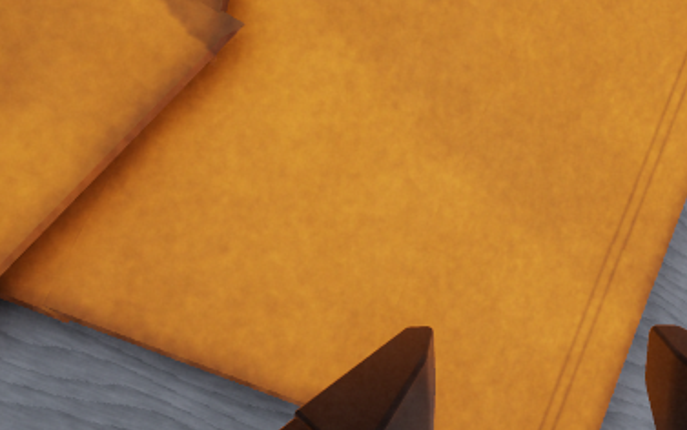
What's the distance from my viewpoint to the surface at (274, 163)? It's roughly 17 cm from the lens.
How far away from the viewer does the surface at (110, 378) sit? About 17 cm from the camera.
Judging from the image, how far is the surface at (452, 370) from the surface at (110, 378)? Straight line: 8 cm.
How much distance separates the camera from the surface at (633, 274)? 19 cm from the camera.
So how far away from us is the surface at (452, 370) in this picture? It's about 18 cm away.
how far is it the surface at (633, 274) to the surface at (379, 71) Around 9 cm, point to point.
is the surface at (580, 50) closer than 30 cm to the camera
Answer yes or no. Yes.
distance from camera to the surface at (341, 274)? 17 cm, roughly.
